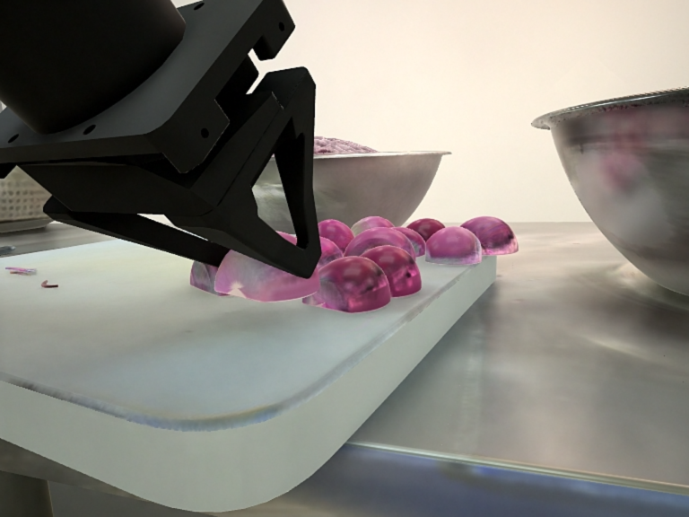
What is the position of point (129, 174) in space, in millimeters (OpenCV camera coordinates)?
(-60, -24, 135)

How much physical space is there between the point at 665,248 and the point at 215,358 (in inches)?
10.69

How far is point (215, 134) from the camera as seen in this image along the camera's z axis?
12.1 cm

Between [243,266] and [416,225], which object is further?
[416,225]

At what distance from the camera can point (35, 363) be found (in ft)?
0.576

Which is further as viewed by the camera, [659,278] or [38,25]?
[659,278]

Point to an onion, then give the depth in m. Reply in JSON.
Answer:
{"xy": [351, 278], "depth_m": 0.226}

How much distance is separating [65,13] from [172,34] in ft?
0.094

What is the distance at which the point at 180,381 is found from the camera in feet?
0.513

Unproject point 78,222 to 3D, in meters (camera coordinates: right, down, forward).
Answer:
(-0.095, -0.013, 0.172)

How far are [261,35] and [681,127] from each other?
22.2 cm

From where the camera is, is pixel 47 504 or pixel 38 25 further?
pixel 47 504

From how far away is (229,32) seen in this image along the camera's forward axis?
0.417ft

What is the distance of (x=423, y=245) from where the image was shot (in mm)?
364

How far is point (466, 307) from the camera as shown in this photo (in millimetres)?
311

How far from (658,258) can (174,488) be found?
308mm

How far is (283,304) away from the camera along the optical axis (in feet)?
0.797

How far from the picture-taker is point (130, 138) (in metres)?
0.114
